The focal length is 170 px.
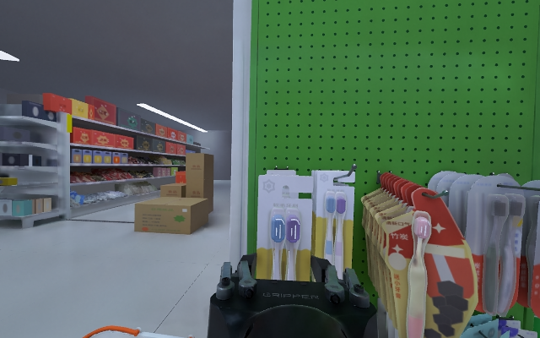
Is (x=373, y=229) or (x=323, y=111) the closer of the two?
(x=373, y=229)

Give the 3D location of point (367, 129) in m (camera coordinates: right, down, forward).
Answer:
(0.214, -0.086, 0.377)

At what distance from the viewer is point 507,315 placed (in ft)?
1.184

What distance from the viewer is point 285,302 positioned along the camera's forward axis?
0.096 m

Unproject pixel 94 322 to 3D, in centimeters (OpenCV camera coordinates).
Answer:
(-88.7, 77.2, 86.4)

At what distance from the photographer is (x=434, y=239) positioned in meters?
0.238

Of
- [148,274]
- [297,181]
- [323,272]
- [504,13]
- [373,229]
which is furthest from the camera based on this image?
[148,274]

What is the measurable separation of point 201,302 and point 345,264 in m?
1.069

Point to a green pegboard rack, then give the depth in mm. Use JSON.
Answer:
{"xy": [423, 82], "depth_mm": 365}

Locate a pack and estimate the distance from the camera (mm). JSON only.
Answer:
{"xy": [399, 186], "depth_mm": 292}

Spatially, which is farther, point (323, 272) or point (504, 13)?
point (504, 13)

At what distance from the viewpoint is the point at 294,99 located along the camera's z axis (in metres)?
0.388

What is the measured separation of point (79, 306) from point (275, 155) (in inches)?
57.28

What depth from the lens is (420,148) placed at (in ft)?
1.209

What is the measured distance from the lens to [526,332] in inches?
13.06

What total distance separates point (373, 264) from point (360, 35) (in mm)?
486

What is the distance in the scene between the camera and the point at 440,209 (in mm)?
234

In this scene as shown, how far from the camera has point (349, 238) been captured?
299 mm

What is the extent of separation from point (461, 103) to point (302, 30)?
37.2 cm
